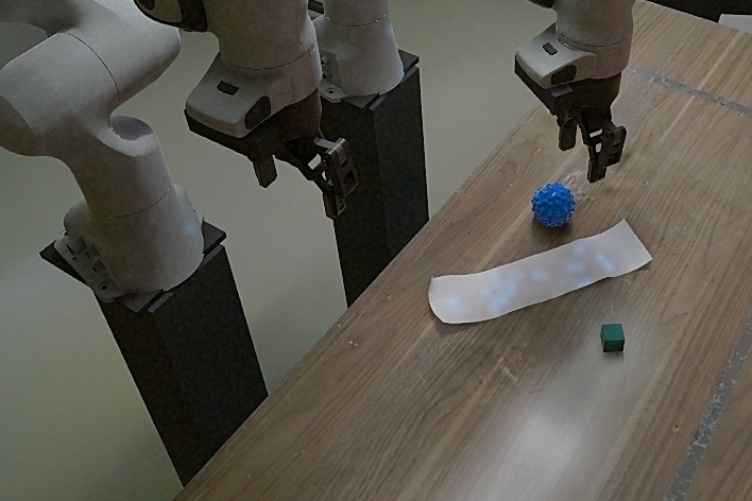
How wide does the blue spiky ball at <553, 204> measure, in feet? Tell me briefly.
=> The blue spiky ball at <553, 204> is approximately 0.2 ft in width.
